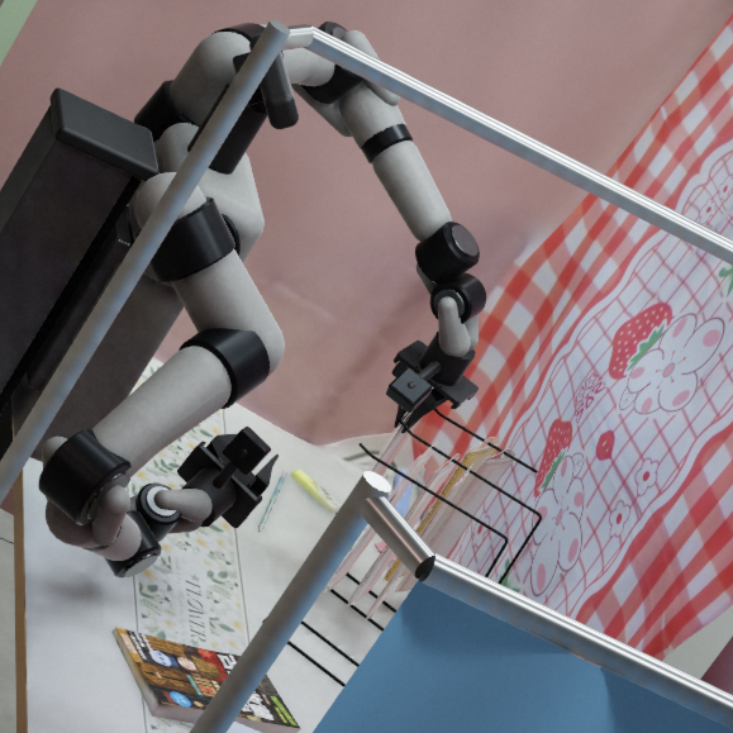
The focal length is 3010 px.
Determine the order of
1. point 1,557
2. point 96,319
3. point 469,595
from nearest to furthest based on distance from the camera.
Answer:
point 469,595
point 96,319
point 1,557

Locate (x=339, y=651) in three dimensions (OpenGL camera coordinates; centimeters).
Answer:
(-3.3, -35.9, -379.0)

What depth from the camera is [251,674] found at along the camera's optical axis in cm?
209.1

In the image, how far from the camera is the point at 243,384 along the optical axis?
334.6cm

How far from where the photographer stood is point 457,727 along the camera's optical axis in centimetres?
206.9

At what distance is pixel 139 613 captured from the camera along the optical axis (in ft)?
11.83

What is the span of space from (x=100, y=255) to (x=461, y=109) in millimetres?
777

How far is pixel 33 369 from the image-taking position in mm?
3536

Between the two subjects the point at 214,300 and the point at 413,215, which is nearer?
the point at 214,300

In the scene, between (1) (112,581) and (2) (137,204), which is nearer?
(2) (137,204)

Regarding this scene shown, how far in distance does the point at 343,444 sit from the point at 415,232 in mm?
549

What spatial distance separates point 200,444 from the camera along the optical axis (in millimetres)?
3624

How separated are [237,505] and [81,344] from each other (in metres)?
0.83

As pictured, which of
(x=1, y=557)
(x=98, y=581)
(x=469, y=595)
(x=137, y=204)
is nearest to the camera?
(x=469, y=595)

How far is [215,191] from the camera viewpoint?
341.2cm

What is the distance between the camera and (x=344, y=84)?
3.77 meters

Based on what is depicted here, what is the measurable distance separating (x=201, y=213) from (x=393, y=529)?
135.5 centimetres

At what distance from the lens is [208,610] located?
12.143 ft

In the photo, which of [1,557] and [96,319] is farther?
[1,557]

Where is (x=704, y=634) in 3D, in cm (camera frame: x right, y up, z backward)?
(61.6, -48.9, -548.4)

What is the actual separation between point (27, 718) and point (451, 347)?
2.585 feet

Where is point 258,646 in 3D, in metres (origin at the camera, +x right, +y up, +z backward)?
(-0.075, -0.194, -2.084)

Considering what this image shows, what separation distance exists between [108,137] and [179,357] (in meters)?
0.28
